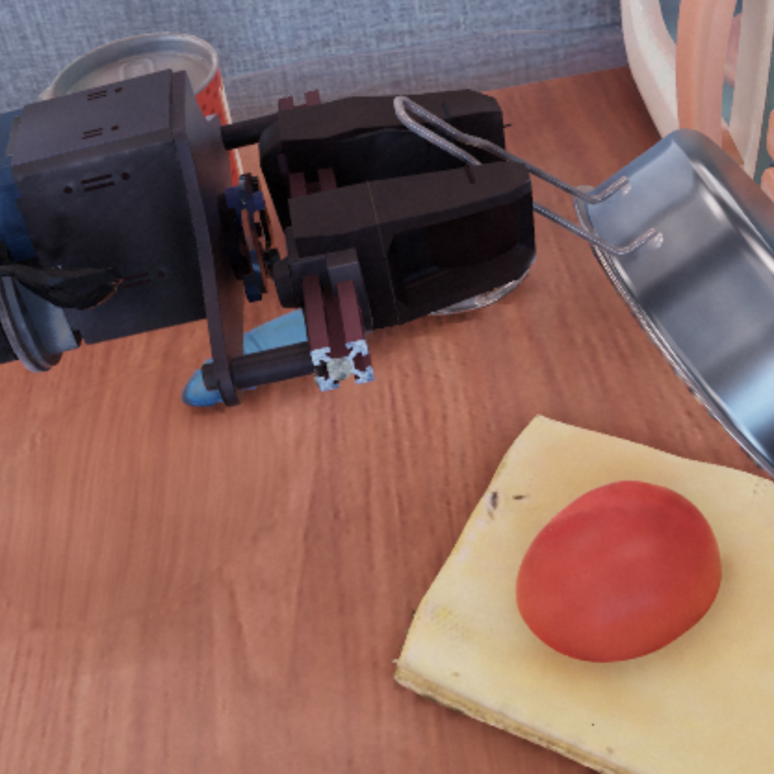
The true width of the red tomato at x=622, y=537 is 5.6 cm.
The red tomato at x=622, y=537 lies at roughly 31.1 cm from the camera.
